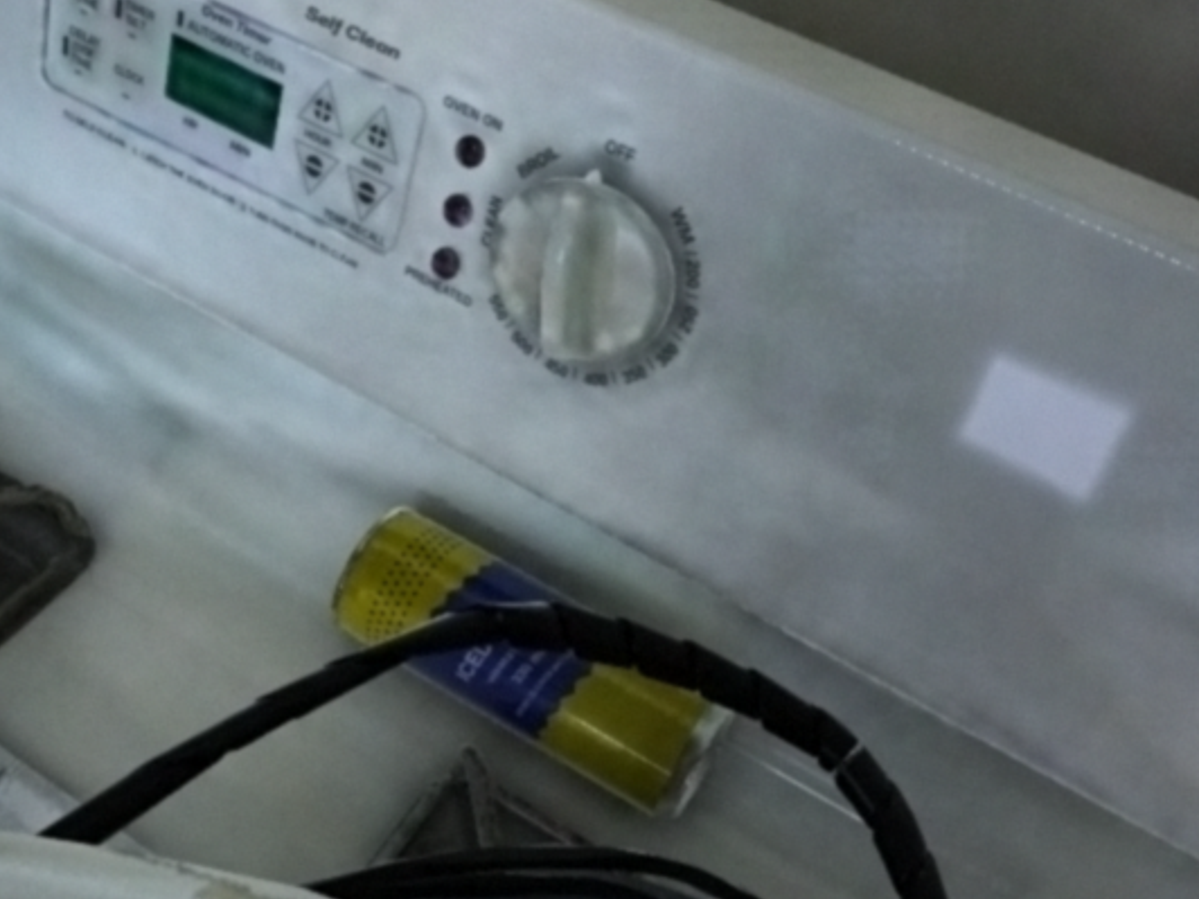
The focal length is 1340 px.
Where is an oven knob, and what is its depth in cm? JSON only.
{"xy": [609, 294], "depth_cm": 36.8}
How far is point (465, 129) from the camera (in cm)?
38.6
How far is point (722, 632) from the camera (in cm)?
48.1
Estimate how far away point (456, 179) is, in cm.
39.3
